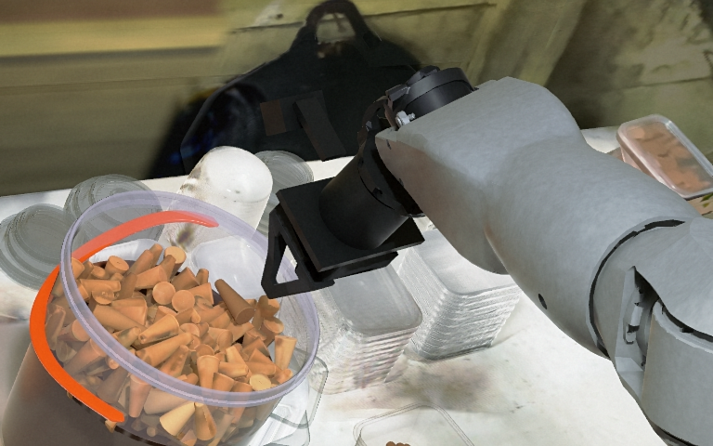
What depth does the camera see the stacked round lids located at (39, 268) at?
213 centimeters.
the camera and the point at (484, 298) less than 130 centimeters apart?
No.
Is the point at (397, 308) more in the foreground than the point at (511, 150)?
No.
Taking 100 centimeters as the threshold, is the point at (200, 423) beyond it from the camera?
Yes.
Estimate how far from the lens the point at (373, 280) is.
220 centimeters.
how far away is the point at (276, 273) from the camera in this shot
193 centimeters.
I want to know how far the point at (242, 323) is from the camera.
198 centimeters.
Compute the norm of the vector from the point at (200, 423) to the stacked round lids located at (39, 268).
31 centimeters.
